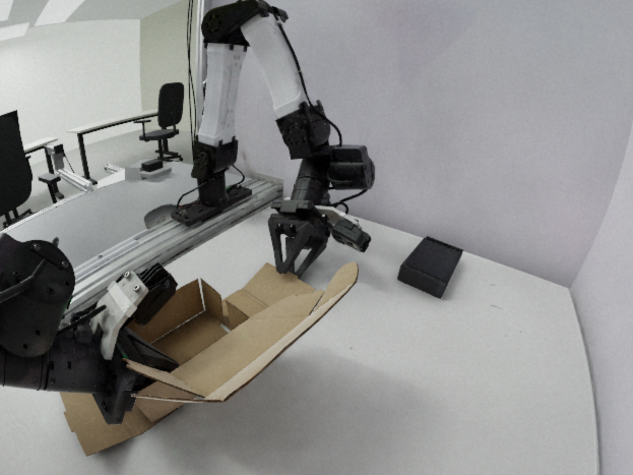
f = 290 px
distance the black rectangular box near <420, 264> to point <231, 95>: 0.447 meters
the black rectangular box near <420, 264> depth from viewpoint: 0.449 meters
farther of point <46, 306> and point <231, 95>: point <231, 95>
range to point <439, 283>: 0.409 meters
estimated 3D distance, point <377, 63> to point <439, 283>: 0.426 meters
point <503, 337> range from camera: 0.345 meters
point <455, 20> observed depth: 0.380 meters
